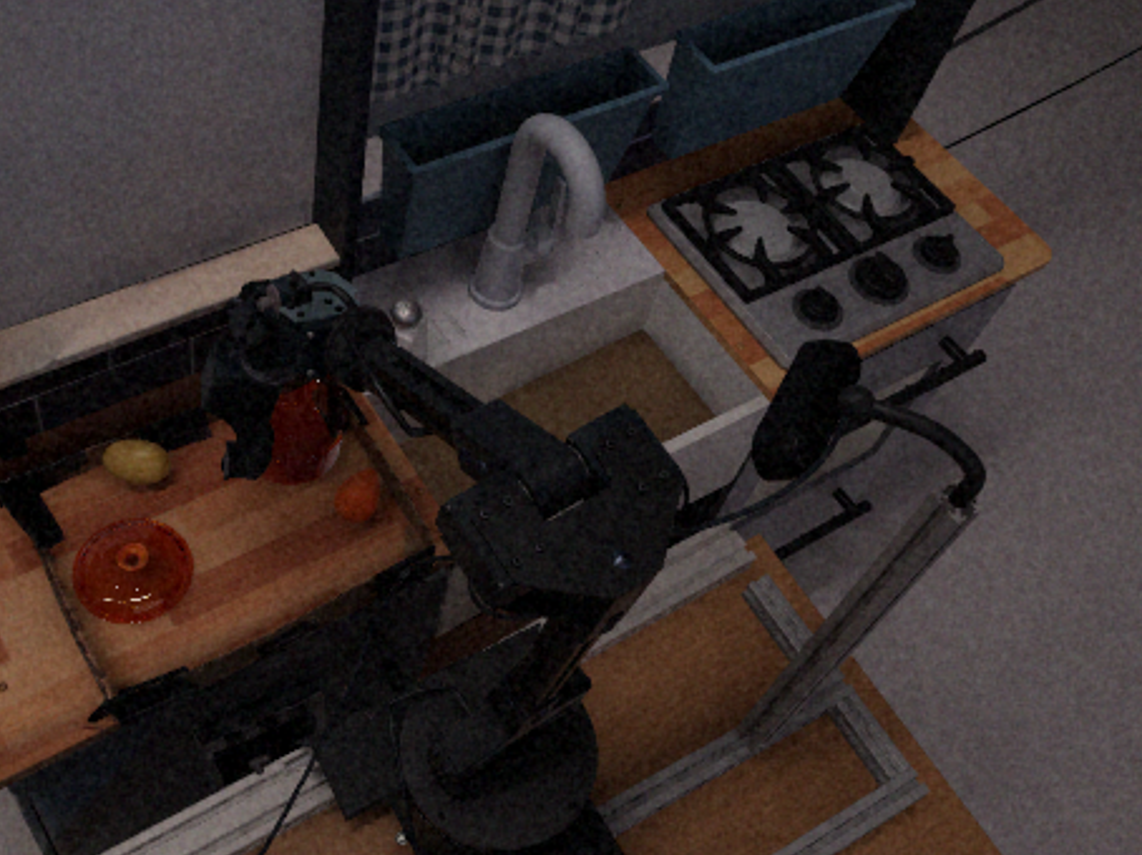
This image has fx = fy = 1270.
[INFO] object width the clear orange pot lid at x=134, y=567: 0.084 m
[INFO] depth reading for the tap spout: 1.036 m
